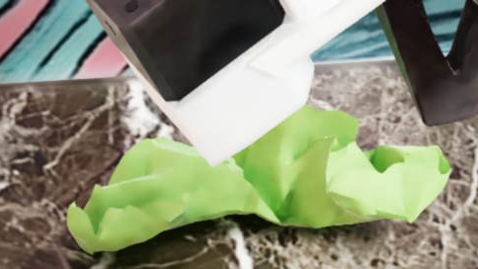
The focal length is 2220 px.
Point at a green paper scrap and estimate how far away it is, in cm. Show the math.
Position in the image: (148, 197)
Endpoints: (93, 189), (442, 154)
Apparent size = sqrt((442 - 93)^2 + (189 - 154)^2) = 351 px
Physical size: about 10.1 cm
Depth = focal length * physical size / apparent size = 2220 * 10.1 / 351 = 63.9 cm
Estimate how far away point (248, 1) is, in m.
0.45
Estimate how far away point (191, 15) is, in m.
0.44
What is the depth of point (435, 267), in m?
0.64
